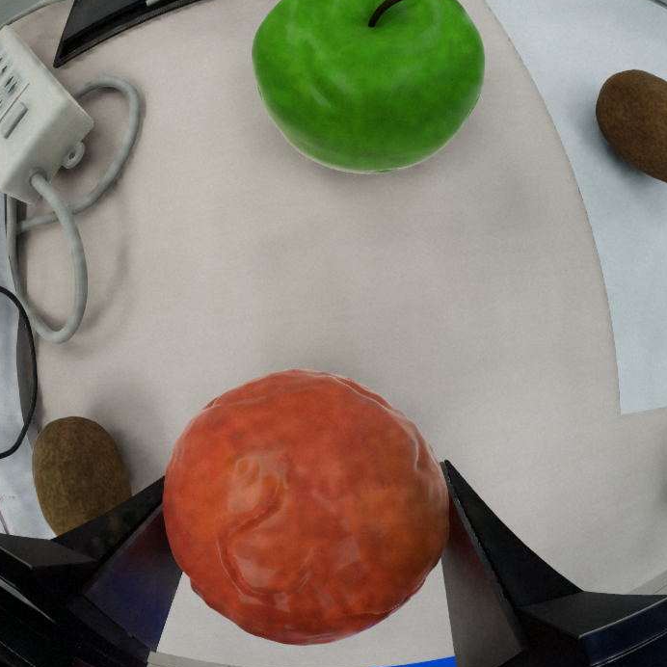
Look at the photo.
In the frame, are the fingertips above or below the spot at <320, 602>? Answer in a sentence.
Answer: The fingertips appear above the spot at <320, 602> in the frame.
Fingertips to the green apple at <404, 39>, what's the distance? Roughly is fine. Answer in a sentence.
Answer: The straight-line distance between the gripper tips and the green apple at <404, 39> is 13 cm.
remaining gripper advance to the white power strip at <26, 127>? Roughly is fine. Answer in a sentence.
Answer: The gripper's remaining advance to be level with the white power strip at <26, 127> is 5 cm.
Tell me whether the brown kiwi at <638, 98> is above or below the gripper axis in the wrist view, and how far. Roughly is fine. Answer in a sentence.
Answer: In the gripper frame, the brown kiwi at <638, 98>'s up/down displacement from the approach line is 14 cm up.
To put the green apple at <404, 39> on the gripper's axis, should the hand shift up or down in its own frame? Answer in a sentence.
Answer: To aim directly at the green apple at <404, 39>, the end effector must shift, in its own frame, up.
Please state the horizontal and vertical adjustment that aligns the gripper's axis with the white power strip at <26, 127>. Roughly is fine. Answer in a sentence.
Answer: The sideways and vertical offset from the gripper's axis to the white power strip at <26, 127> is 15 cm to the left and 13 cm up.
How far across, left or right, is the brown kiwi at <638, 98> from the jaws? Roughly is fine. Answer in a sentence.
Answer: The lateral shift required before the jaws line up with the brown kiwi at <638, 98> is 14 cm to the right.
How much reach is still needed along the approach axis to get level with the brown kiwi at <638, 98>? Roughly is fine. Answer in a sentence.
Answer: In the pointing direction, the distance still to close between the jaws and the brown kiwi at <638, 98> is 6 cm.
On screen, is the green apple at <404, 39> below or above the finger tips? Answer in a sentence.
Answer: The green apple at <404, 39> appears above the finger tips in the picture.
